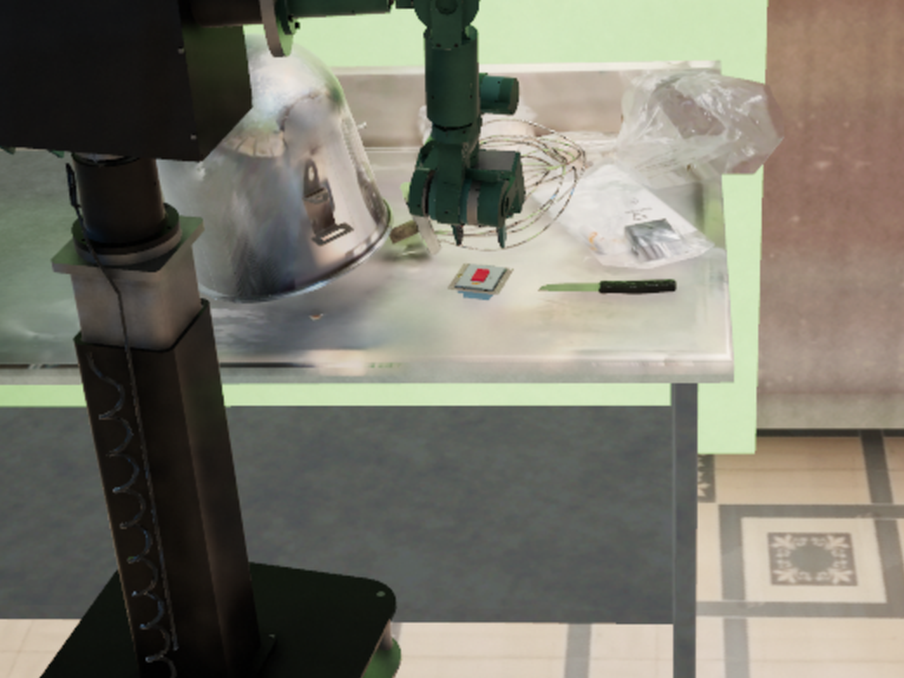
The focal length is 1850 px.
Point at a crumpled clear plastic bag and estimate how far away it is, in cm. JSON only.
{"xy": [655, 148], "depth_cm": 315.5}
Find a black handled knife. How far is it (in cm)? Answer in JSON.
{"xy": [663, 288], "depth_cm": 284.1}
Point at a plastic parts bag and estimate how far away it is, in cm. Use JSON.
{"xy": [622, 215], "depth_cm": 304.3}
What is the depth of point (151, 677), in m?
2.658
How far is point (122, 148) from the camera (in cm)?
218.1
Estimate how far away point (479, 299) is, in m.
2.856
